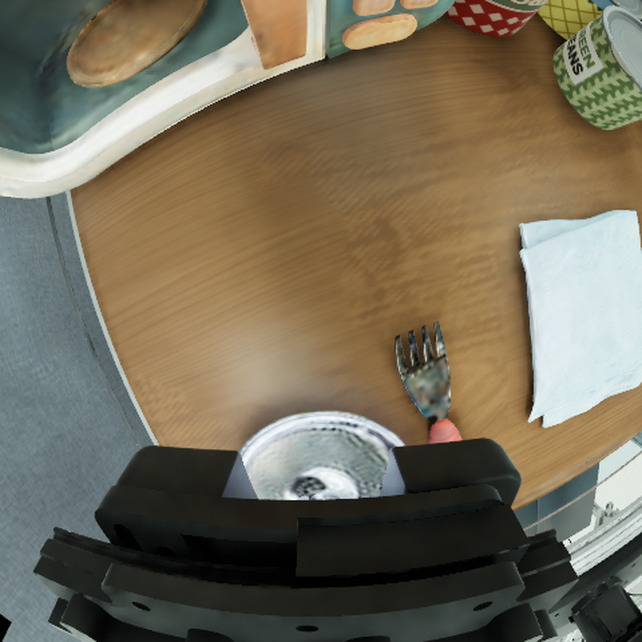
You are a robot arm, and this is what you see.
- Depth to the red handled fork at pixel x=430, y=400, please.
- 0.154 m
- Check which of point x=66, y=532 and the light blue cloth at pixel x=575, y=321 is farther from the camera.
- the light blue cloth at pixel x=575, y=321
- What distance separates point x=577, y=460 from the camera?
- 0.166 m
